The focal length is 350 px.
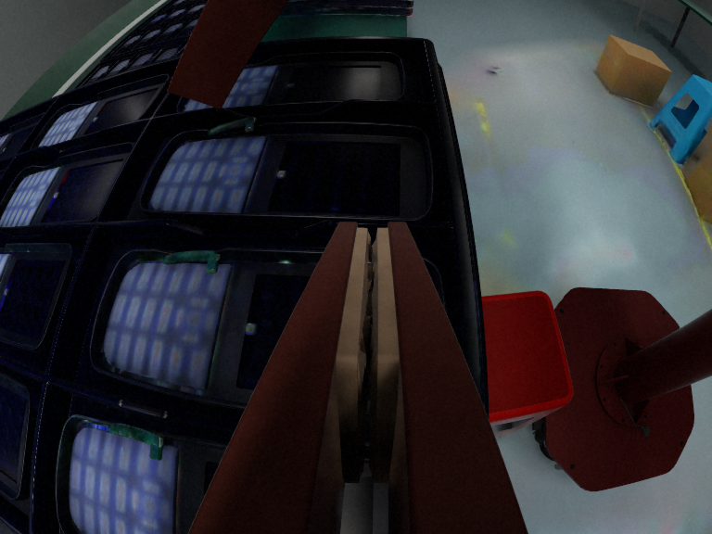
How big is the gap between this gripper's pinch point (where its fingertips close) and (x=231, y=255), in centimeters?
6.5

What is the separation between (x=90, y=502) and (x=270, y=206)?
0.429 feet

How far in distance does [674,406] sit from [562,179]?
1.066 m

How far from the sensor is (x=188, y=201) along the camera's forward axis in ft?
0.429

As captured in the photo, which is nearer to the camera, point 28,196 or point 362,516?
point 362,516

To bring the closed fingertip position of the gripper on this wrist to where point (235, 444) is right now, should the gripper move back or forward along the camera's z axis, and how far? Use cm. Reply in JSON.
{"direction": "back", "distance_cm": 4.9}

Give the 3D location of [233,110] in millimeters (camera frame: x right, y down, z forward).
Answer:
(-60, -76, 153)

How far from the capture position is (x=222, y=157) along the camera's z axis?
14.2 cm

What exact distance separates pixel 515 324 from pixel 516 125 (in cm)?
134.8

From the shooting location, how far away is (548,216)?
126.4 cm

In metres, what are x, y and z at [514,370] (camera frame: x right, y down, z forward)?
(0.284, 0.185, 0.566)

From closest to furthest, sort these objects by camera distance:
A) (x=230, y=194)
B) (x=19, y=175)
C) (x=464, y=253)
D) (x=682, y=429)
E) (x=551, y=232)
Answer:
(x=464, y=253), (x=230, y=194), (x=19, y=175), (x=682, y=429), (x=551, y=232)

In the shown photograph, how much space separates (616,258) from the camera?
1.157m

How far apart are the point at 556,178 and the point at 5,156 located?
5.625 feet

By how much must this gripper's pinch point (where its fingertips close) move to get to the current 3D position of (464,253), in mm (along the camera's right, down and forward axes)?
(30, -7, 33)

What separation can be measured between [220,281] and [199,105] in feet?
0.366

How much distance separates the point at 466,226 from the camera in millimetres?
108

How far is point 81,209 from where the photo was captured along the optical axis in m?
0.139

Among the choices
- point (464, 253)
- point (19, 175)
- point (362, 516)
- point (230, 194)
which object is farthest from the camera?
point (19, 175)

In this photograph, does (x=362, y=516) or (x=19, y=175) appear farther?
(x=19, y=175)

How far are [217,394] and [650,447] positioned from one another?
3.523 feet

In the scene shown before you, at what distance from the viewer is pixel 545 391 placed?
541 mm

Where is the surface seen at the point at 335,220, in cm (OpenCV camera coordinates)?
(-0.7, -1.5, 11.1)

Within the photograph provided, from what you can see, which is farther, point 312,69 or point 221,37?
point 312,69

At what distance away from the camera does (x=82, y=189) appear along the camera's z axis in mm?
146

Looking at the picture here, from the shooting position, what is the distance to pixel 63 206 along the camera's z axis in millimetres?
142

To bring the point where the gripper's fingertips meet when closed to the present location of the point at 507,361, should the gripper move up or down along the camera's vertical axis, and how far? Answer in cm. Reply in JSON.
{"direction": "down", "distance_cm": 16.6}
